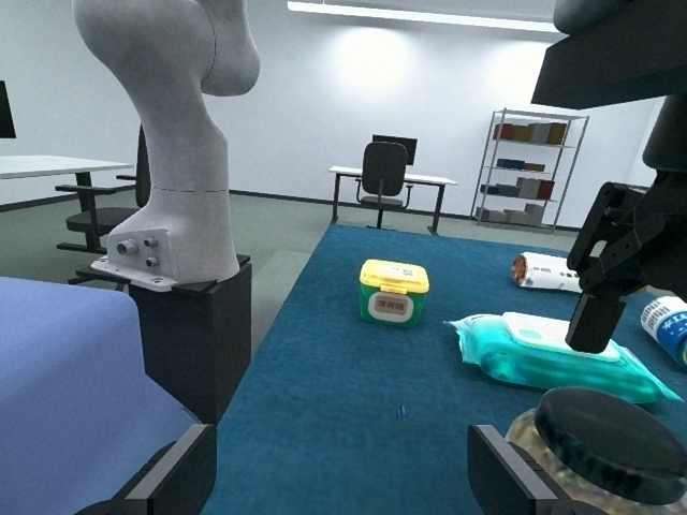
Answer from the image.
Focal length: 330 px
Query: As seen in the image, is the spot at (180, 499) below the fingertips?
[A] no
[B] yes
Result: B
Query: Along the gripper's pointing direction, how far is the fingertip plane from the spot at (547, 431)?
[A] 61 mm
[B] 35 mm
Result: A
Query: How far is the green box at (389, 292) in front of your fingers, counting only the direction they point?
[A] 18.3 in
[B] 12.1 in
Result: B
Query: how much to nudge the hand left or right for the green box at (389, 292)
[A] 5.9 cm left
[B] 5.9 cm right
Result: B
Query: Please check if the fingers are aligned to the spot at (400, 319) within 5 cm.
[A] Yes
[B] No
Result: B
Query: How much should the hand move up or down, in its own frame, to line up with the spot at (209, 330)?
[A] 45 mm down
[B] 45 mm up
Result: A
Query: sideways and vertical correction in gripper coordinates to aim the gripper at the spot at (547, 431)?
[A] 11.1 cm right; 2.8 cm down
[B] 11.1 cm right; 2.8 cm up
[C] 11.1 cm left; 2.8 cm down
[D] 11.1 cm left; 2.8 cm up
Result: A
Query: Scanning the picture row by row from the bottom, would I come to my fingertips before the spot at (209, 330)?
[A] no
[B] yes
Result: B
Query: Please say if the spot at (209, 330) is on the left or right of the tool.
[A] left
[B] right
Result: A
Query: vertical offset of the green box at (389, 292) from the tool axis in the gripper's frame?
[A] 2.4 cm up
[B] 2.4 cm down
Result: A
